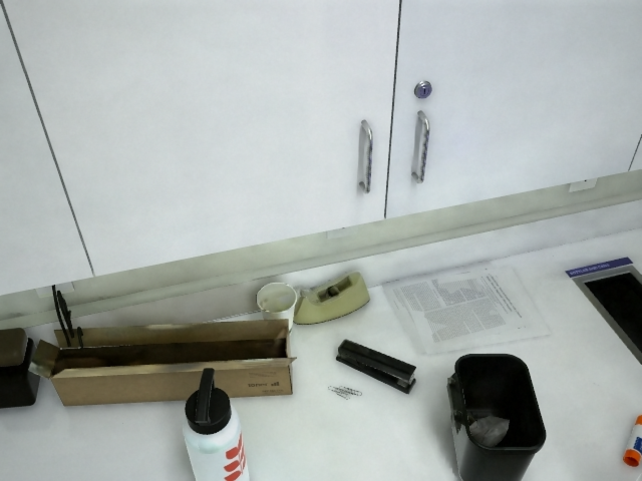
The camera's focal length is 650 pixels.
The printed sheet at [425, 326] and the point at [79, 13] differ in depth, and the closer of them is the point at [79, 13].
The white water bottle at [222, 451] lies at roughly 101.1 centimetres from the camera.
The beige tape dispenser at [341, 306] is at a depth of 143.8 centimetres.
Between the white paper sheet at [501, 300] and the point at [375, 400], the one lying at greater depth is the white paper sheet at [501, 300].
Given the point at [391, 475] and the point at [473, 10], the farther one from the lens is the point at [391, 475].
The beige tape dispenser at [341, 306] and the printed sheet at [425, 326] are 19.0 centimetres apart.
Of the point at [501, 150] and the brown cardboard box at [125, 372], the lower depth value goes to the point at [501, 150].
